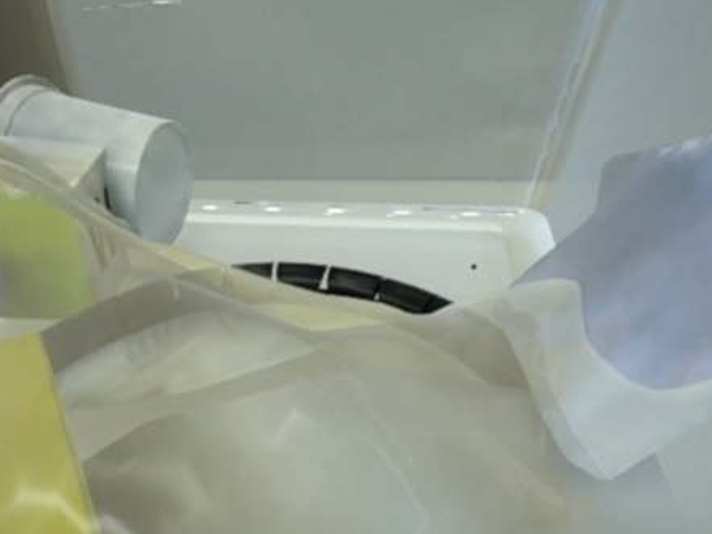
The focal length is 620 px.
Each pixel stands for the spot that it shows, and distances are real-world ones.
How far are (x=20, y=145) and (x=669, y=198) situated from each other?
141 millimetres

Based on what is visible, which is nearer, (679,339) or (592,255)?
(679,339)

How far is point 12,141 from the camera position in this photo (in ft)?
0.516

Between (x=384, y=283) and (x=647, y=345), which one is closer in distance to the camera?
(x=647, y=345)

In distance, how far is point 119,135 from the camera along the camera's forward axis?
0.539 ft

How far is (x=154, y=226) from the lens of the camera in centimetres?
17.7

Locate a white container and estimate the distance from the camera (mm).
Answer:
[157,170], 174 mm

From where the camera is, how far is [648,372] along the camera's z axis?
8.6 cm

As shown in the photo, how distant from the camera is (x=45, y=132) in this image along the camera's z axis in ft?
0.536

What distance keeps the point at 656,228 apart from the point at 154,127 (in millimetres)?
120

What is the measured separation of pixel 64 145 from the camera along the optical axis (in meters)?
0.159

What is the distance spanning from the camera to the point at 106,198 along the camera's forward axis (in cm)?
16.1

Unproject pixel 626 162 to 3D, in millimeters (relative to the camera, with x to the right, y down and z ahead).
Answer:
(40, -15, 118)

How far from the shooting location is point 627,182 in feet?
0.376

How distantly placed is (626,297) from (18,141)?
143 mm

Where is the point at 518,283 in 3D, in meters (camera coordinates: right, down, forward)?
(0.027, 0.004, 0.121)

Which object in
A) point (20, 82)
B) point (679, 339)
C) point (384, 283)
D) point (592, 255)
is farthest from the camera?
point (20, 82)
